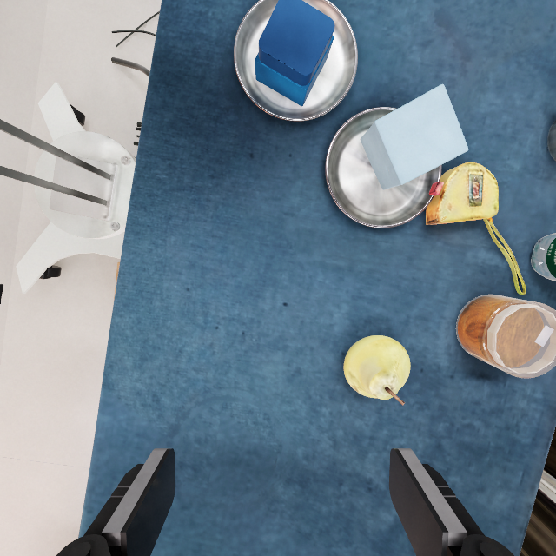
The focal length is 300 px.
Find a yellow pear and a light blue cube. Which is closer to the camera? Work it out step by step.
Yellow pear: at (372, 367), depth ~ 31.6 cm
Light blue cube: at (426, 120), depth ~ 28.4 cm
Depths: 28.4 < 31.6
Closer to the camera: light blue cube
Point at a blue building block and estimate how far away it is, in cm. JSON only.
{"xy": [290, 61], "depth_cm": 29.2}
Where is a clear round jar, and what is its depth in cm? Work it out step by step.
Pixel: (481, 312)
Edge pixels: (472, 355), (493, 294)
Size in the image = sqrt((493 - 472)**2 + (355 - 294)**2) = 65 px
Actual size ~ 7.9 cm
Distance = focal length * actual size / size in the image = 300 * 7.9 / 65 = 36.5 cm
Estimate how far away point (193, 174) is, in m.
0.354
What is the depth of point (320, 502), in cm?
39.9
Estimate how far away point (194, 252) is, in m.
0.362
